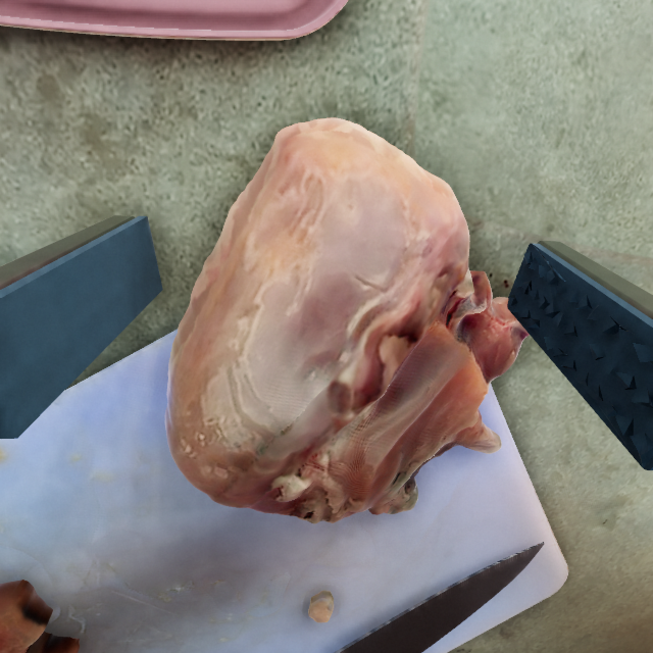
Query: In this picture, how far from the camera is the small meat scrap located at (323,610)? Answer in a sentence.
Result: In this image, the depth of the small meat scrap located at (323,610) is roughly 6 inches.
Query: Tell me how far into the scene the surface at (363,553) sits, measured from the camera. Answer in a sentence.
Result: The distance from the camera to the surface at (363,553) is 6 inches.
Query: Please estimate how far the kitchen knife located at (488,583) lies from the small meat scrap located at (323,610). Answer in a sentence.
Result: The Euclidean distance from the kitchen knife located at (488,583) to the small meat scrap located at (323,610) measures 3 inches.
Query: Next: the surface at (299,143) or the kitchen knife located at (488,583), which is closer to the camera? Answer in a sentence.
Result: Weighing the surface at (299,143) against the kitchen knife located at (488,583) for camera distance, the nearer is the surface at (299,143).
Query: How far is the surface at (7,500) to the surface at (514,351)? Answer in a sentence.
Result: The distance separating the surface at (7,500) and the surface at (514,351) is roughly 7 inches.
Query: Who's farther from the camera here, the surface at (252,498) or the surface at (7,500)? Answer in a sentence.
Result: Between the surface at (252,498) and the surface at (7,500), the one lying at greater depth is the surface at (7,500).
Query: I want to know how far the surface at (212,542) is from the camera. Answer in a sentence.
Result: By my estimate, the surface at (212,542) is 5 inches from the camera.
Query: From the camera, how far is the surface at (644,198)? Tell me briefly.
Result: The camera depth at the surface at (644,198) is 5 inches.
